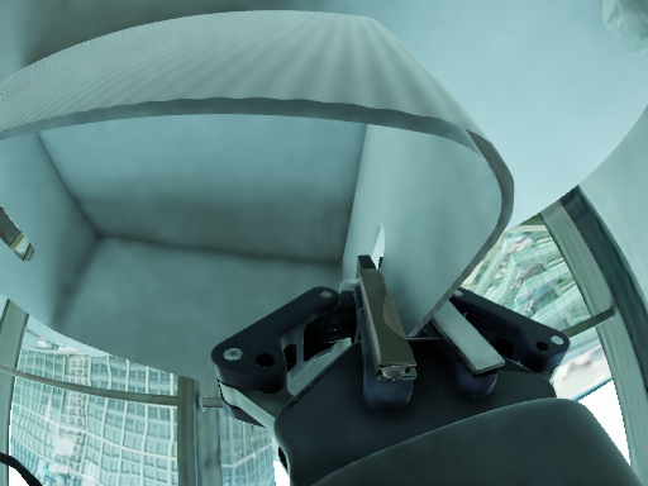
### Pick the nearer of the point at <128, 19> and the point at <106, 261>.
point at <128, 19>

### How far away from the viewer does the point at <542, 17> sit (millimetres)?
173

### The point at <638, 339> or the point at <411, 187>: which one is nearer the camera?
point at <411, 187>

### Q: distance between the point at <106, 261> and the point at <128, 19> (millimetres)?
301

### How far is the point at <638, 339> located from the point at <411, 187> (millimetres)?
1191

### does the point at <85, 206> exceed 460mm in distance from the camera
no

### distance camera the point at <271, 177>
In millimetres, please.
251

